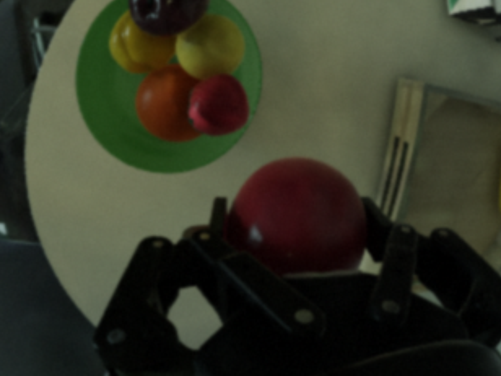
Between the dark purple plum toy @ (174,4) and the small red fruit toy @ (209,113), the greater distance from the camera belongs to the small red fruit toy.
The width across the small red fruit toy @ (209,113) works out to 4 cm.
